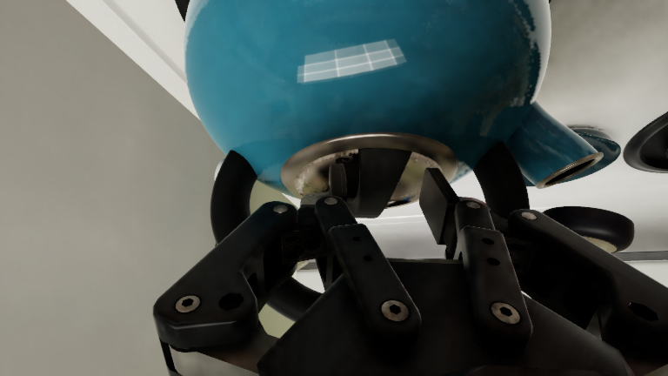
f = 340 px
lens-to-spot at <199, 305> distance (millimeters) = 78
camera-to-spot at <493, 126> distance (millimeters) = 157
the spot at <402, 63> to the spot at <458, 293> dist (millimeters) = 82
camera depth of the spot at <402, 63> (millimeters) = 123
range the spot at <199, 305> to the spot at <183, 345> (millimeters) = 9
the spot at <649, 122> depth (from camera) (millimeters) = 349
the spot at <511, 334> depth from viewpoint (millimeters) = 71
